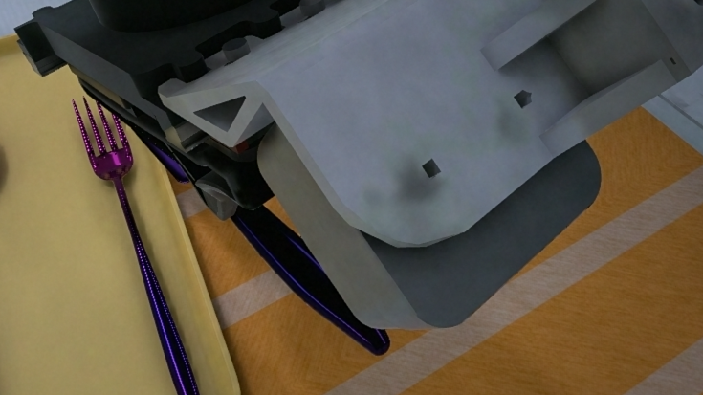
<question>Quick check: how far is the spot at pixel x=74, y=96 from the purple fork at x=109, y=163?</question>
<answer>2.6 inches</answer>
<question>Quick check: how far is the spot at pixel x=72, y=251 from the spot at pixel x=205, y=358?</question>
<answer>3.7 inches</answer>
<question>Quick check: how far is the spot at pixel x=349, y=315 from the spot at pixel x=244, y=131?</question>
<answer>5.3 inches</answer>
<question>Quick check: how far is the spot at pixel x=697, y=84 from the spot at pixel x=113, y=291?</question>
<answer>14.4 inches</answer>
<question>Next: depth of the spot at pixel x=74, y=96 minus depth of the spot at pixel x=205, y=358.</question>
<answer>3.8 inches</answer>
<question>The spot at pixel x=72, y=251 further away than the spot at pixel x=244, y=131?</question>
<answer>Yes</answer>
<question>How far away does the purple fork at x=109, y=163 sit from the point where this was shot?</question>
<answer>13.1 inches</answer>
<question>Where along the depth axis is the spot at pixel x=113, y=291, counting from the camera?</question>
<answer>11.3 inches</answer>
